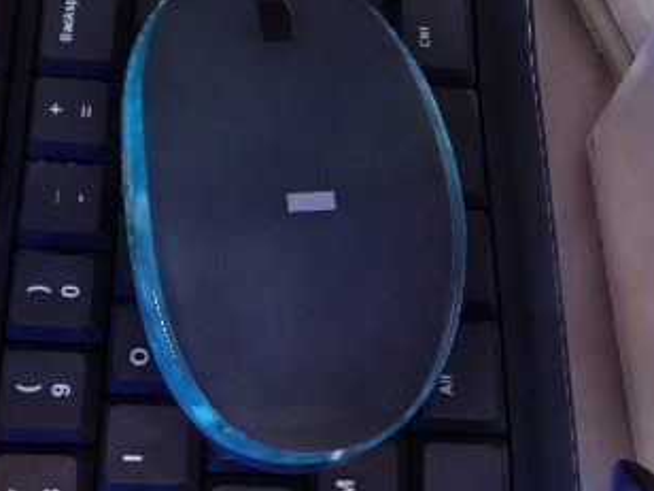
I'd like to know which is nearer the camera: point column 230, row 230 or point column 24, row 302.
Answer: Point column 230, row 230
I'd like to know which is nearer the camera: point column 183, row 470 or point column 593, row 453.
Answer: Point column 183, row 470
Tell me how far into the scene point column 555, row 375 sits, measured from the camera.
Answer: 20.5 cm
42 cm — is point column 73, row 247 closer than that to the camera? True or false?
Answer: True
